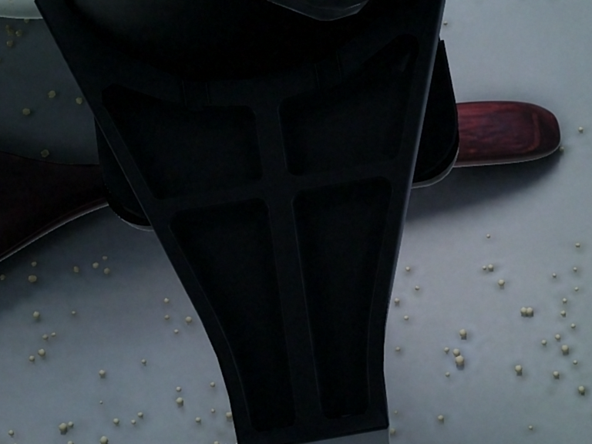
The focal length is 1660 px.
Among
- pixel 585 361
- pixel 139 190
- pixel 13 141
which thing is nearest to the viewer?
pixel 139 190

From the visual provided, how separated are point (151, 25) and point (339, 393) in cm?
5.6

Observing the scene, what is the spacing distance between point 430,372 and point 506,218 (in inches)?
1.57

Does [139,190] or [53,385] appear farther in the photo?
[53,385]

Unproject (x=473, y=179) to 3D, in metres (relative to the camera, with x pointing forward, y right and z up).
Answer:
(0.373, 0.040, 0.010)

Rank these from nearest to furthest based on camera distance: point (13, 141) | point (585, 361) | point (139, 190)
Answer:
point (139, 190), point (585, 361), point (13, 141)

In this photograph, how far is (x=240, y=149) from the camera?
0.779 feet

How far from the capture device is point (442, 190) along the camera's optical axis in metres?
0.372

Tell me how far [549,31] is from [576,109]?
21mm

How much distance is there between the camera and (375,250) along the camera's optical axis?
230 mm

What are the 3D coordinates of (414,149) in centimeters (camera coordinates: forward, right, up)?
(23.1, 1.6, 1.0)

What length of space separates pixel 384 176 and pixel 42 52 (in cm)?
18.2

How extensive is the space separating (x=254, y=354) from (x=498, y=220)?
151mm

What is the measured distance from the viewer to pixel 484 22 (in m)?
0.389

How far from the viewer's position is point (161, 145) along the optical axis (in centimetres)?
23.9

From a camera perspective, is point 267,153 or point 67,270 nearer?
point 267,153

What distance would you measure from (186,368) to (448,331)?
0.057 meters

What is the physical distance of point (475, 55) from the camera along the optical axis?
1.264 feet

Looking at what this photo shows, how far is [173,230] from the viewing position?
0.761ft

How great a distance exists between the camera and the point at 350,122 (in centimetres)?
23.8

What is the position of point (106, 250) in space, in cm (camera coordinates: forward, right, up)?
(37.1, -4.2, -0.6)

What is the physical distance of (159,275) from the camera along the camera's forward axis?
1.208ft

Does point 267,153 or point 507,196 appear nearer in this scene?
point 267,153
